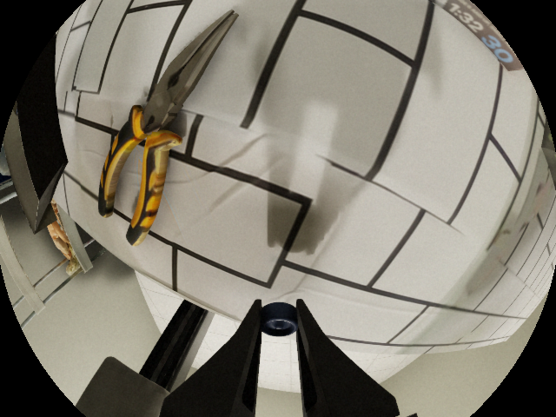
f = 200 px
**Is the small dark blue wheel at x=279, y=326 nearer the camera than the surface at x=88, y=321 is?**
yep

**For my depth test, please say which of the surface at x=79, y=287 and the surface at x=136, y=323 is the farther object.**
the surface at x=136, y=323

**In terms of distance to the camera, which is greater: the surface at x=196, y=307 or the surface at x=218, y=33?**
the surface at x=196, y=307

**How far from the small dark blue wheel at x=279, y=326 is the surface at x=196, y=307? Roughly is fine.**
around 61 cm

**How far is the surface at x=182, y=65 from where the picture was taken? Roughly is fine.**
around 7 cm

**Estimate how far from the lens the surface at x=304, y=354 is. Roughly is fine.**
around 8 cm

**The surface at x=182, y=65 is how far from the surface at x=88, y=321? Roughly is fine.**
around 153 cm

**If I drew a straight line from the surface at x=304, y=354 to the surface at x=136, y=323, how long would it be? Roughly is fine.**
around 193 cm

